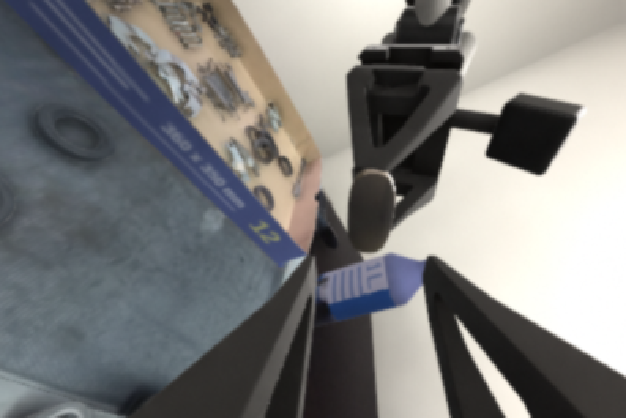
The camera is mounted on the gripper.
whats the distance to the black rubber seal seen at <106, 139> from the gripper fingers 248 millimeters
Determine whether the spot at <92, 49> or the spot at <131, 341> is closer to the gripper's fingertip. The spot at <131, 341>
If you want to line up with the cardboard parts tray seen at <212, 171>, is it a left or a right move? Left
